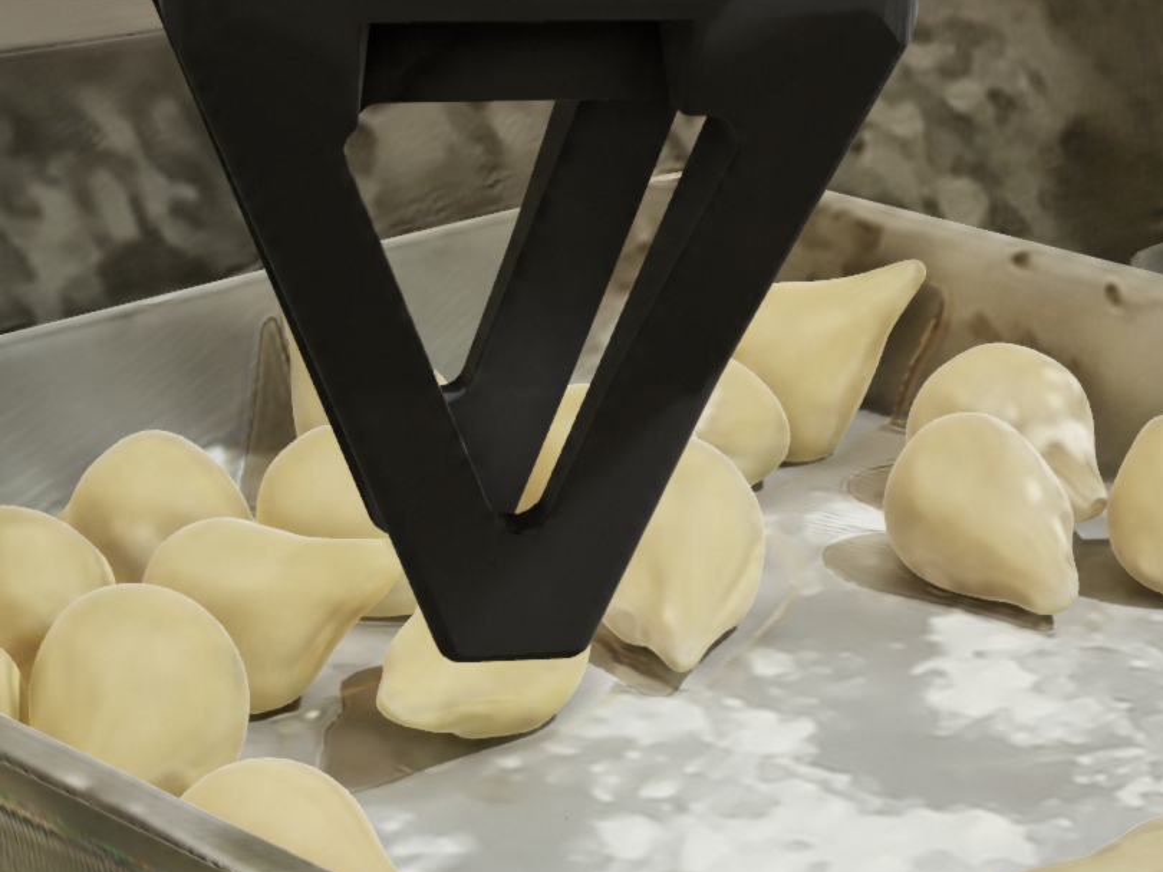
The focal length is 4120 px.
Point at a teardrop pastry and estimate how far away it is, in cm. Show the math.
Position in the image: (988, 476)
Edge pixels: (887, 481), (1072, 529)
Size in the image = √((1072 - 887)² + (529 - 481)²) = 191 px
True size ≈ 3.3 cm
Depth = focal length · true size / size in the image = 4120 · 3.3 / 191 = 71.2 cm
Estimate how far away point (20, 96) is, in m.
0.71
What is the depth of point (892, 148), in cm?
84.3
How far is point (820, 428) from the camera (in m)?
0.75
